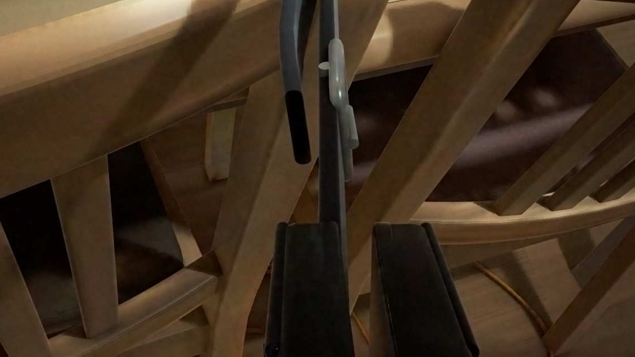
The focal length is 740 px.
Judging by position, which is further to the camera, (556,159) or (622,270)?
(622,270)

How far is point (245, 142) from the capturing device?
0.389 metres

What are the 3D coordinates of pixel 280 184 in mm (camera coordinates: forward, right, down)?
(401, -20, 3)

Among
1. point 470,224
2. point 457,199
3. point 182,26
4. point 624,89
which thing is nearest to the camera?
point 182,26

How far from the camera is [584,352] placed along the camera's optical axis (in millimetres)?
1172

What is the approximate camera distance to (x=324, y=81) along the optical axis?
0.352 ft

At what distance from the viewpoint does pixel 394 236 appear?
0.081m

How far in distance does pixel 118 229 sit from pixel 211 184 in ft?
1.937

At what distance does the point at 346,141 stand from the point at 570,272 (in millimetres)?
1230

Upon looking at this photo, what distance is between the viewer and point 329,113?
0.332 feet

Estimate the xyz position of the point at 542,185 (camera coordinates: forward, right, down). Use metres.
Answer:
(0.551, 0.167, 0.005)

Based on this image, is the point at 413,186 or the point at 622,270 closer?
the point at 413,186

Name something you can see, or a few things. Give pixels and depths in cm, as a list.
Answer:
- power cord [507, 288]: 120.1 cm

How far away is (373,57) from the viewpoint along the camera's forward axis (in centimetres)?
39.3

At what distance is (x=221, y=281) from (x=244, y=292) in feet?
0.112

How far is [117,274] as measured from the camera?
0.621m

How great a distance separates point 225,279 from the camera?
0.529 m

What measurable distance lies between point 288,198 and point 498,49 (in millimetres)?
144
